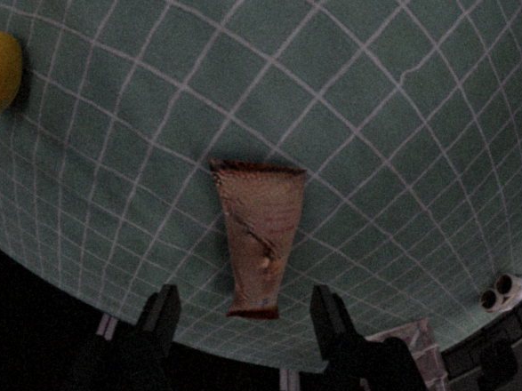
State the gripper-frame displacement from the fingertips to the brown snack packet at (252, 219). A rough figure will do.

0 inches right, 1 inch up and 2 inches forward from the fingertips.

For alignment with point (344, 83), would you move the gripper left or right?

It's right for point (344, 83).

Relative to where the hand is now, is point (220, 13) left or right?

Should be left.

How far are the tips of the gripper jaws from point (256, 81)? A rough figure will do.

My estimate: 5 inches.

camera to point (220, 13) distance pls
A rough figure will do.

Somewhere near 4 inches.

